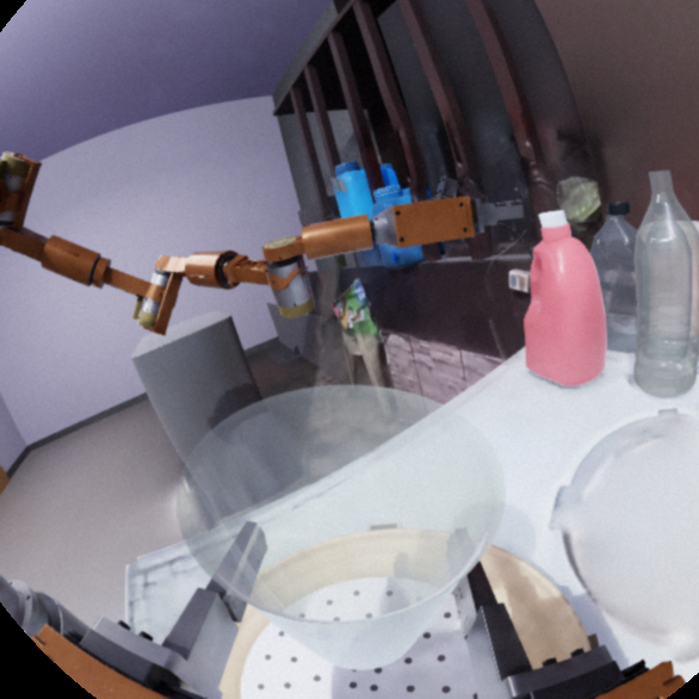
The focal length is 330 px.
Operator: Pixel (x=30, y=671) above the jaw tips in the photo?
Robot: no
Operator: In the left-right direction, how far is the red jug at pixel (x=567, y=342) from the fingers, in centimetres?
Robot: 26.3 cm to the right
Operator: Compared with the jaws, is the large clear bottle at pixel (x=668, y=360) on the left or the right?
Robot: right
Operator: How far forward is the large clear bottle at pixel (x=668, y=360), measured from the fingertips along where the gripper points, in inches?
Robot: 7.9 in
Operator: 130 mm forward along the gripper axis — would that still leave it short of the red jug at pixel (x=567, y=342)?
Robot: yes
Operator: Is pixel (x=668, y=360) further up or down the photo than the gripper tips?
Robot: up
